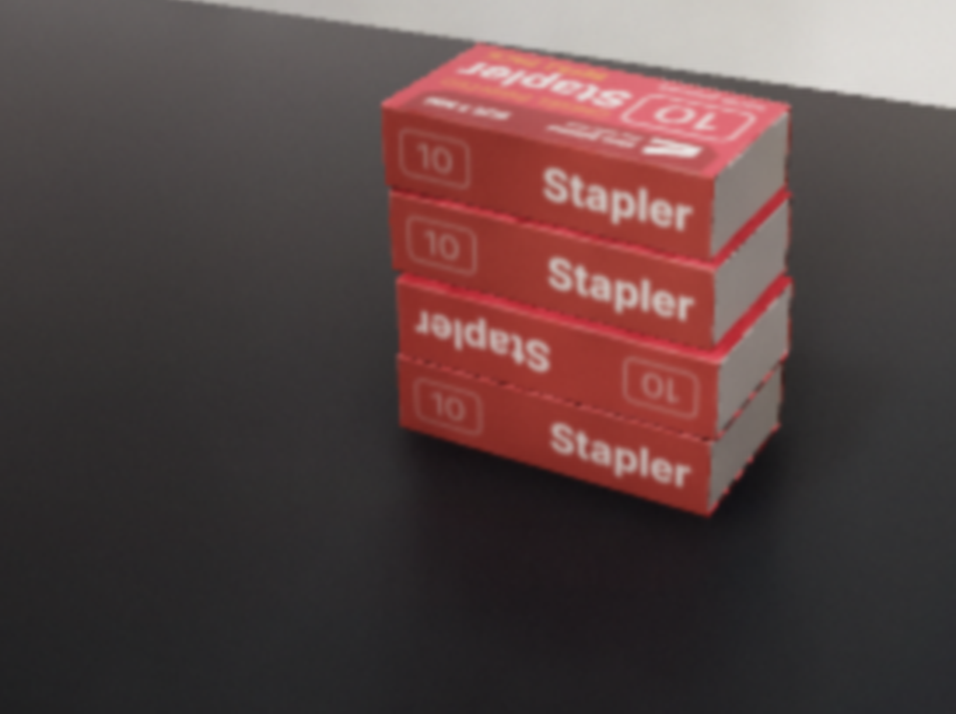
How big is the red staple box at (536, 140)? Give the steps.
Actual size ≈ 5.7 cm
Edges: (382, 110), (783, 190)
Size in pixels = √((783 − 382)² + (190 − 110)²) = 409 px
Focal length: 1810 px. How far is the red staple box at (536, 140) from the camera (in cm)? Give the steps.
Depth = focal length × actual size / size in pixels = 1810 × 5.7 / 409 = 25.2 cm
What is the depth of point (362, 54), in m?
0.411
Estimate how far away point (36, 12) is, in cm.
42.9
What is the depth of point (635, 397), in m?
0.249
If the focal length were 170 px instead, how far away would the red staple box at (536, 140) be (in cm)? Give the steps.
Depth = focal length × actual size / size in pixels = 170 × 5.7 / 409 = 2.4 cm
